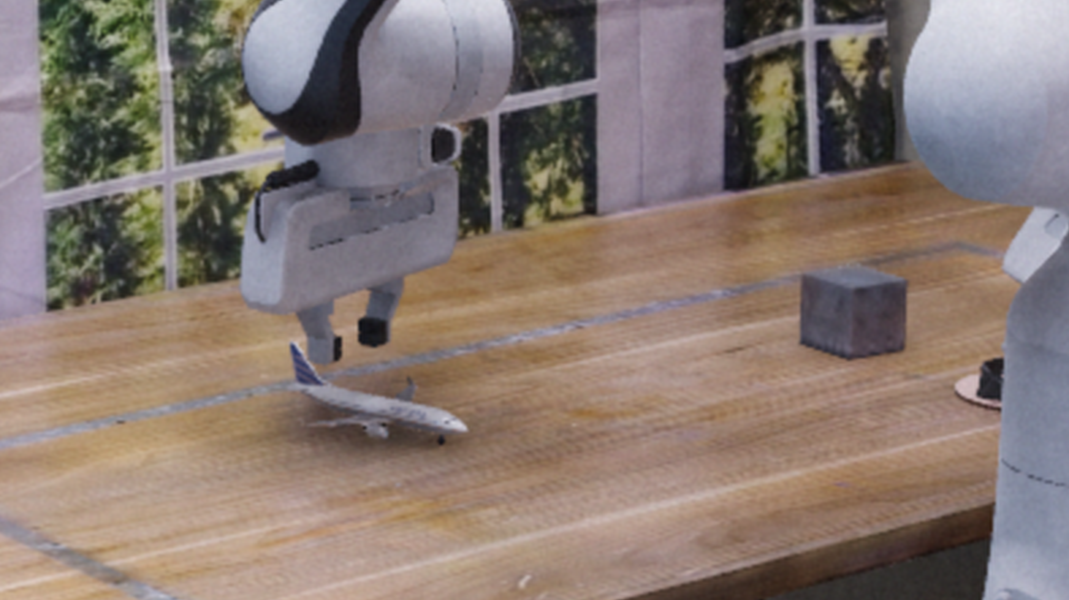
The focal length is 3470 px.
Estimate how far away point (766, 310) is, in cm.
261.6
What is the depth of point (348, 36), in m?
2.081
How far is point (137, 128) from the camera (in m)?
2.644
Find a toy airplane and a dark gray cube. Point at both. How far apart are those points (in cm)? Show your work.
Toy airplane: pixel (413, 416), depth ≈ 227.6 cm
Dark gray cube: pixel (842, 313), depth ≈ 247.4 cm
Offset in the image plane ≈ 32.8 cm
Depth offset = 247.4 − 227.6 = 19.8 cm
Straight-line distance = √(offset in the image plane² + depth offset²) = √(32.8² + 19.8²) = 38.3 cm
